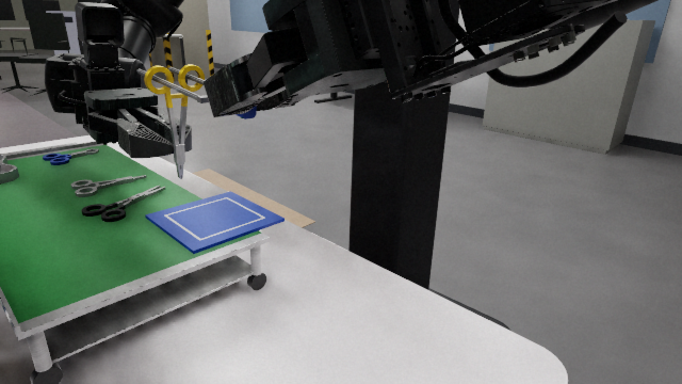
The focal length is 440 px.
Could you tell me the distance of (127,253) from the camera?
1.490ft

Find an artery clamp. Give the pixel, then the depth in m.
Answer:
(84, 186), 0.614 m

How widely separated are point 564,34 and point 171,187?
0.566 m

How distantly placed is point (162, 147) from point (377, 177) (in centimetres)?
58.5

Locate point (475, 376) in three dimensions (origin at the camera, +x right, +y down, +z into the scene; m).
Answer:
(0.124, 0.169, 0.403)

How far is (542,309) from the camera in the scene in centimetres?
178.1

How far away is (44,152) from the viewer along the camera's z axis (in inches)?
30.17

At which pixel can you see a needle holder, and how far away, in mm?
(179, 164), 475 mm

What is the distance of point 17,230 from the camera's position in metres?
0.494

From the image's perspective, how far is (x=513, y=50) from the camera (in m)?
0.183

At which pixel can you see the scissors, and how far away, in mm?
(128, 203), 560 mm

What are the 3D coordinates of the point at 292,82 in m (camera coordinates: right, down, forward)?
(-0.028, -0.063, 0.253)

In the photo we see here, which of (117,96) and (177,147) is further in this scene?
(117,96)

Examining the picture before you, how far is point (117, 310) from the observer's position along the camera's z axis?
17.14 inches

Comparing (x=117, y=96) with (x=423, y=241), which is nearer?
(x=117, y=96)

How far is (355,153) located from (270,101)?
0.664 metres

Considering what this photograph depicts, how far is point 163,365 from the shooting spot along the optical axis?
0.405 meters

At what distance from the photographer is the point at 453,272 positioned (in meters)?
2.024

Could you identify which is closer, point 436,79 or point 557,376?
point 436,79

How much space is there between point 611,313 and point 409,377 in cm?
174.6
